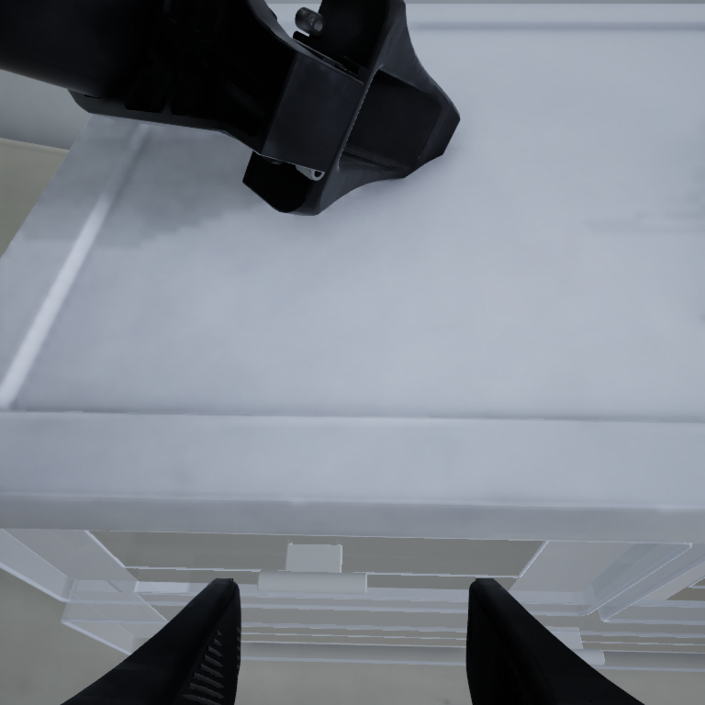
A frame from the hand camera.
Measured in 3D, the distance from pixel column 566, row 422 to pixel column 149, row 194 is 13.8 centimetres.
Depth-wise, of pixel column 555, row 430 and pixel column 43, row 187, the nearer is pixel column 555, row 430.
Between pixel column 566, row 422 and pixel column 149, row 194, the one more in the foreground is pixel column 566, row 422.
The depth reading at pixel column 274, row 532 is 11.7 centimetres.
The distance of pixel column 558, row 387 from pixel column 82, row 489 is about 10.2 centimetres.
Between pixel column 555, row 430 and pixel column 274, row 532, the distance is 6.3 centimetres.
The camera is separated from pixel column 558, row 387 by 12.3 centimetres.
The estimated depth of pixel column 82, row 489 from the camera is 10.6 centimetres.
